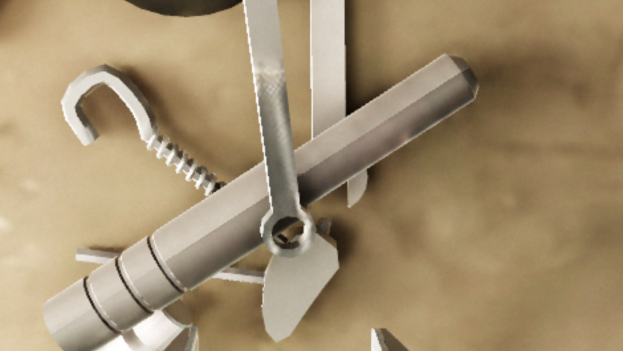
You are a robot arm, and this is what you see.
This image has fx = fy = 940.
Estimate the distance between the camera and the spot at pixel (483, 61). Roughly 0.267 m
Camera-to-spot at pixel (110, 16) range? Roughly 0.256 m
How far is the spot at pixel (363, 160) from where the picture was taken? Roughly 0.254 m
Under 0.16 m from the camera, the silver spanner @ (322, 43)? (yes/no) No
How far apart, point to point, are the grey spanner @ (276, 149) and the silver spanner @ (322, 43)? Roughly 0.035 m
